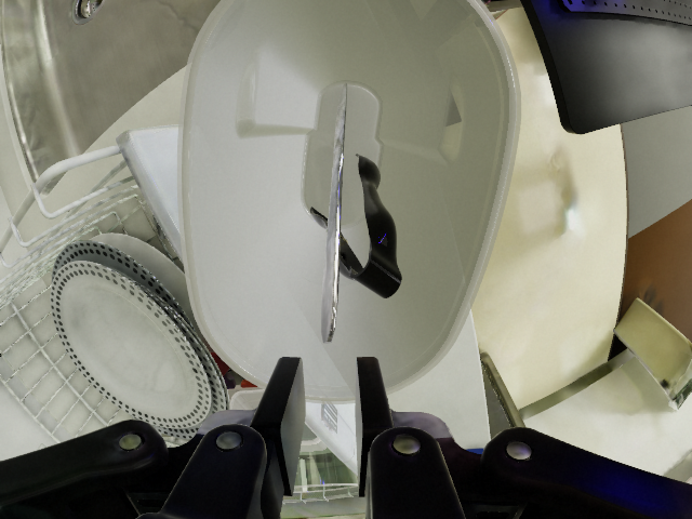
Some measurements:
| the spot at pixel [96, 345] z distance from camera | 11.9 inches. |
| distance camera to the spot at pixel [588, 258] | 49.0 inches. |
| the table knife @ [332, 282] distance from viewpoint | 6.0 inches. |
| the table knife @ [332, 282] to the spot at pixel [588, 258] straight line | 67.4 inches. |
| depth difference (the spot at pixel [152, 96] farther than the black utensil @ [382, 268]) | 3.7 inches. |
